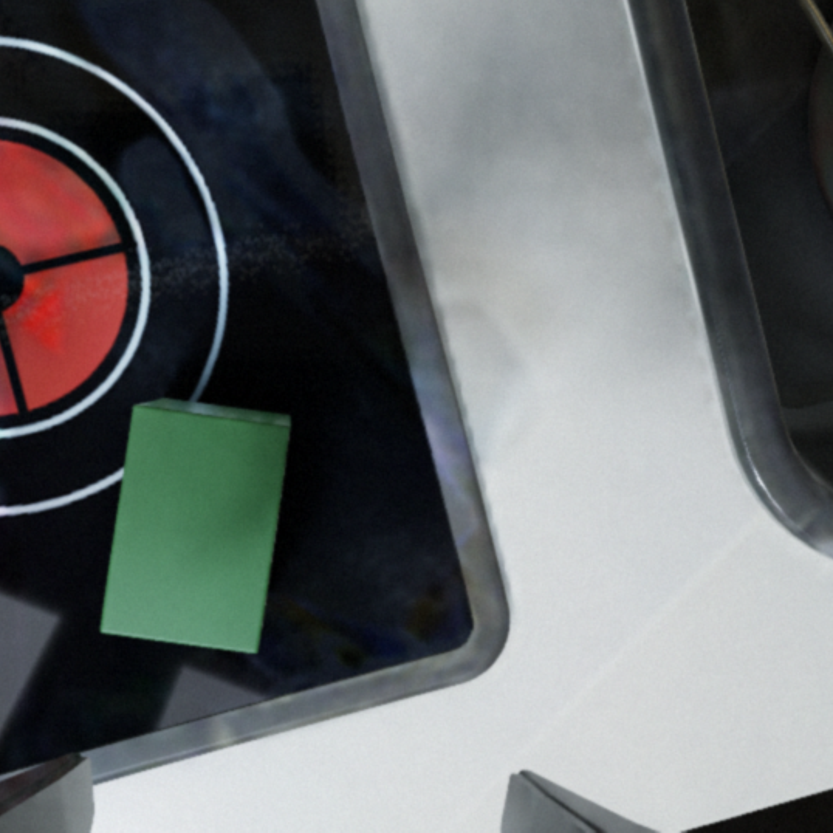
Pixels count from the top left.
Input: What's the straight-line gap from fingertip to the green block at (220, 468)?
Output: Around 58 mm, I'd say.
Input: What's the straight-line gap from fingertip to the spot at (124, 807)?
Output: Around 95 mm, I'd say.
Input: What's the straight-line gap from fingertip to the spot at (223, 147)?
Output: Around 128 mm, I'd say.
